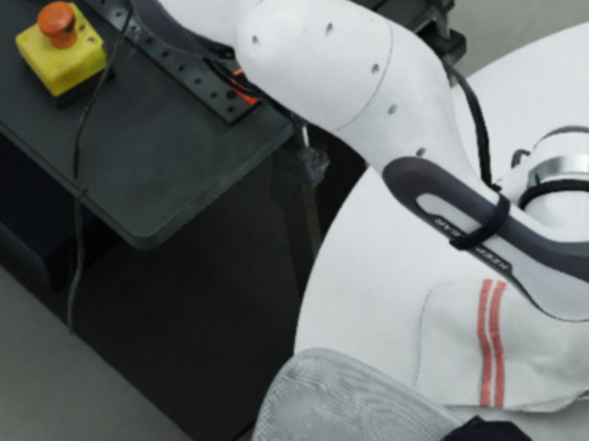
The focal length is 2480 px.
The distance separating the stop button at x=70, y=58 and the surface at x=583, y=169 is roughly 0.6 meters.
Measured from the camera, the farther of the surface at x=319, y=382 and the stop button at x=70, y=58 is the stop button at x=70, y=58.
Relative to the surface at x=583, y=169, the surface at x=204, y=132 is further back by 0.3 meters.
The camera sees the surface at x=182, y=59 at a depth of 2.6 meters.
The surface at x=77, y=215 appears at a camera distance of 2.5 meters.
